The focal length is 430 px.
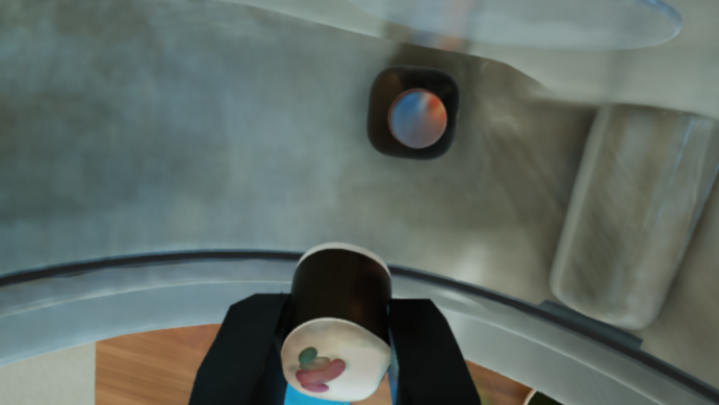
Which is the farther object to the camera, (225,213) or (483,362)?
(483,362)

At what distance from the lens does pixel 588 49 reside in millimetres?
45

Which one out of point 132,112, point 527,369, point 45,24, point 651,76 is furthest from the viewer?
point 527,369

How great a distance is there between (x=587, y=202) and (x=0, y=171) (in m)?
0.151

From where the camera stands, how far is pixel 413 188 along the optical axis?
0.159 meters

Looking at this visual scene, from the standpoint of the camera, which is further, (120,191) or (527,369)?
(527,369)

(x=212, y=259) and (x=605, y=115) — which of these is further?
(x=212, y=259)

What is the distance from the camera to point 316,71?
14.6 centimetres

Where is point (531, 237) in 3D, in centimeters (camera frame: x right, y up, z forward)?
(5.9, -1.2, 14.9)

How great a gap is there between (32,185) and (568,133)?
0.155m

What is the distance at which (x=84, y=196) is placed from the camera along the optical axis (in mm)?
125

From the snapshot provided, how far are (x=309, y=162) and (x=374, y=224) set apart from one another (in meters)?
0.033

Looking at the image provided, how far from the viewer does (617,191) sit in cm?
10.9

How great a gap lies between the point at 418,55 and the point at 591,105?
0.056m

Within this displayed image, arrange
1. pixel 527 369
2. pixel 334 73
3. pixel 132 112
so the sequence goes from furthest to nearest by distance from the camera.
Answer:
1. pixel 527 369
2. pixel 334 73
3. pixel 132 112

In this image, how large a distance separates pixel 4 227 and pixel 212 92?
0.065 meters

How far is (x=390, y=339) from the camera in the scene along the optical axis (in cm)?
11.2

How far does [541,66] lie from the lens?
6.9 centimetres

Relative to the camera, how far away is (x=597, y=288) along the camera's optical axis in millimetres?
116

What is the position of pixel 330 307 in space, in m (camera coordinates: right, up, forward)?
(-0.007, -0.027, 0.110)

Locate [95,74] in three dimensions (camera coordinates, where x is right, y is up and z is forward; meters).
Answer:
(-0.071, 0.034, 0.117)

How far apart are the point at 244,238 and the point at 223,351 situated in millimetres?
60

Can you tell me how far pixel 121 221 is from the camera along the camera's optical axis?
0.134m
